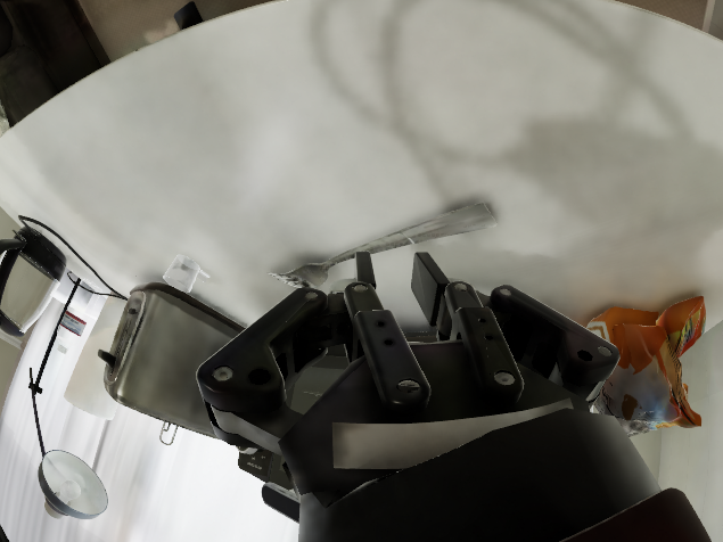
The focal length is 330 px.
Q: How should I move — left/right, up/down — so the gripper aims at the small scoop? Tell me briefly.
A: The move is 0.19 m left and 0.07 m down.
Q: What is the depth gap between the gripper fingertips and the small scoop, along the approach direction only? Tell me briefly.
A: 0.12 m or so.
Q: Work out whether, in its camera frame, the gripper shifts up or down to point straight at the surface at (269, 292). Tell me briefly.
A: Move the hand down.
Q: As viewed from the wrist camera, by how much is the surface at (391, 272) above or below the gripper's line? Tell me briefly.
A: It's 0.03 m down.
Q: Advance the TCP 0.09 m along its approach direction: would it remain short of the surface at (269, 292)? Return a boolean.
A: True
